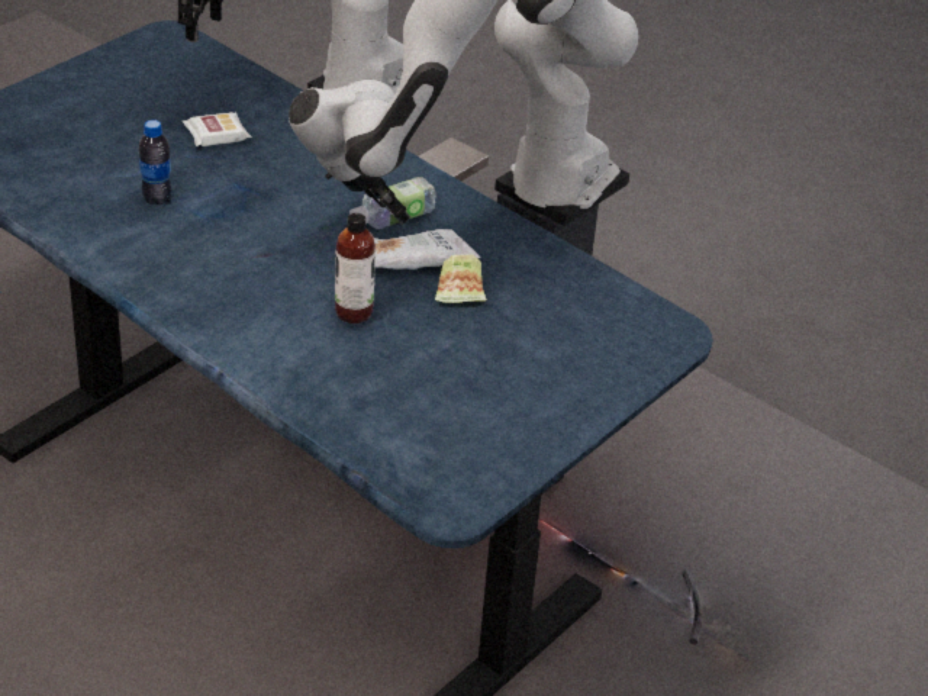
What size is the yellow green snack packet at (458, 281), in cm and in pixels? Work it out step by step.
True size ~ 8.5 cm
Edge pixels: (456, 255), (460, 301)
Size in pixels = sqrt((460 - 456)**2 + (301 - 255)**2) = 46 px
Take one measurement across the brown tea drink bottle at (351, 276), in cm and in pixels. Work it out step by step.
True size ~ 6.5 cm
Edge pixels: (335, 276), (373, 276)
Size in pixels = 373 - 335 = 38 px
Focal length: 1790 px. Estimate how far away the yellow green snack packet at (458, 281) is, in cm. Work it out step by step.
Distance from the camera = focal length * true size / size in pixels = 1790 * 8.5 / 46 = 330.8 cm
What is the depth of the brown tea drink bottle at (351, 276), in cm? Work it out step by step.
Distance from the camera = focal length * true size / size in pixels = 1790 * 6.5 / 38 = 306.2 cm
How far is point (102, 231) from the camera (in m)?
3.252
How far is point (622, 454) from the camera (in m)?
3.977
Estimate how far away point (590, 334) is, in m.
3.100
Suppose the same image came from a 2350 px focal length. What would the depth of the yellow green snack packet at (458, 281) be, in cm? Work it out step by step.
Distance from the camera = focal length * true size / size in pixels = 2350 * 8.5 / 46 = 434.2 cm
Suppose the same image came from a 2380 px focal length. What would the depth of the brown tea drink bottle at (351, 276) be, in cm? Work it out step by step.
Distance from the camera = focal length * true size / size in pixels = 2380 * 6.5 / 38 = 407.1 cm
